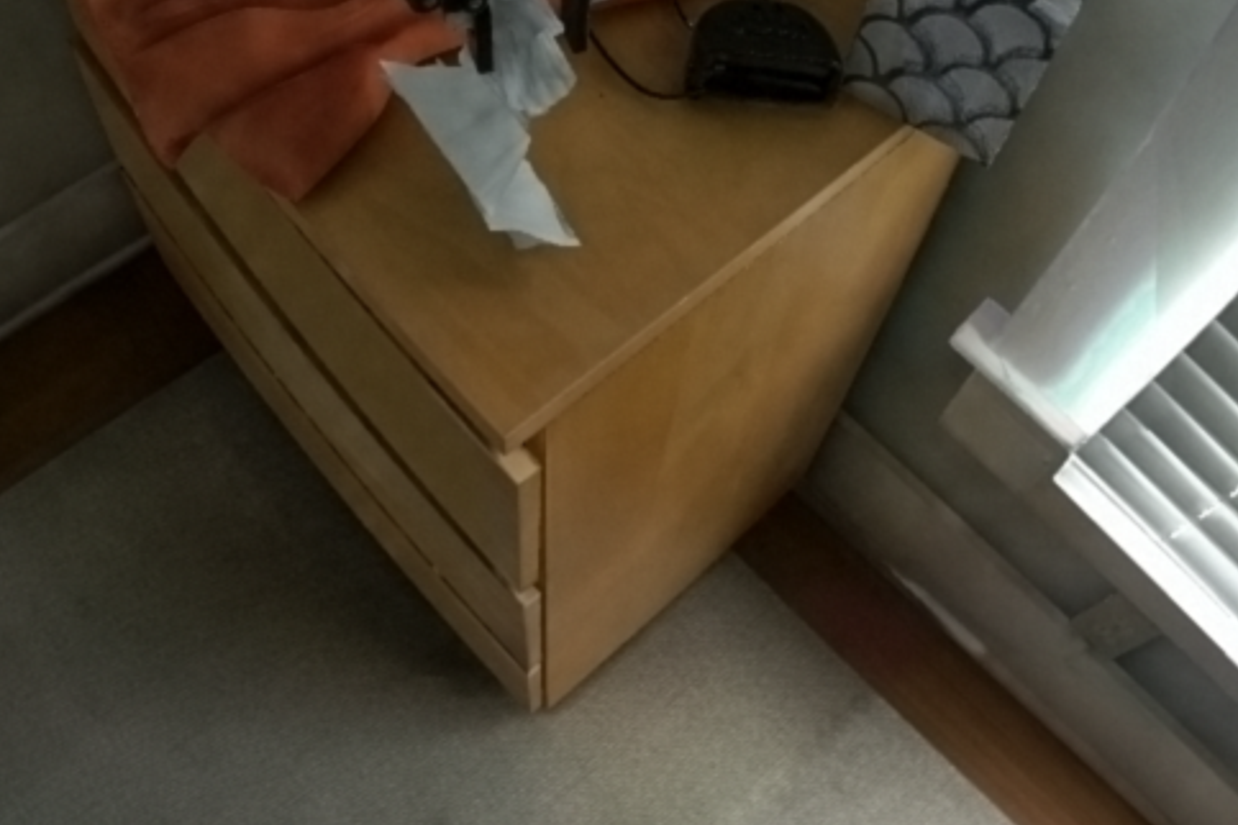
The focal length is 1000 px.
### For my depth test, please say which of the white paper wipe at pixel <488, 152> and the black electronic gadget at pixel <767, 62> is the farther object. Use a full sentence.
Comparing the black electronic gadget at pixel <767, 62> and the white paper wipe at pixel <488, 152>, the more distant object is the black electronic gadget.

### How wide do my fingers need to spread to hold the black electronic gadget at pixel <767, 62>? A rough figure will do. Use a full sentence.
The real width of the black electronic gadget at pixel <767, 62> is roughly 10 centimetres.

